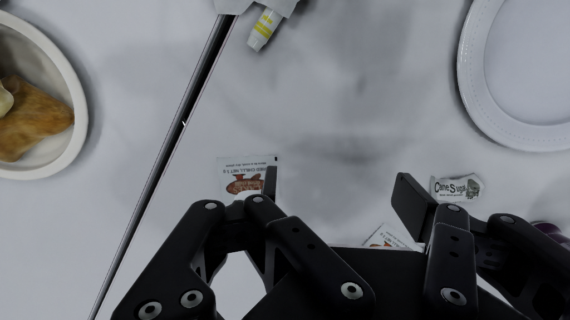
How far does pixel (91, 264) lie from the point of view of this shot? In centimetres, please. Format: JSON
=> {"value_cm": 31.7}
How far is the white dish at (39, 64) from me, looking through this camera? In centimetres, please. Format: JSON
=> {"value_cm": 24.4}
Estimate the distance that separates the paper packet at (473, 190) and the white dish at (39, 64). In centimetres, please. Format: JSON
=> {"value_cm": 42.1}
How far into the scene is the paper packet at (473, 190), counting from the camera? In centimetres, please. Format: JSON
=> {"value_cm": 27.6}
What is the direct line distance between pixel (556, 151) and pixel (91, 264)? In centimetres, please. Format: JSON
=> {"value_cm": 50.6}
How long would a straight line from pixel (292, 234) to pixel (118, 224) be? In centimetres, please. Format: JSON
=> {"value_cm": 28.2}
Between pixel (467, 68) and pixel (527, 297), which is nearer the lens? Format: JSON
=> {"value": "pixel (527, 297)"}
Work out how far pixel (556, 151) is from the camera's viewpoint. In centimetres, please. Format: JSON
=> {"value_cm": 27.3}
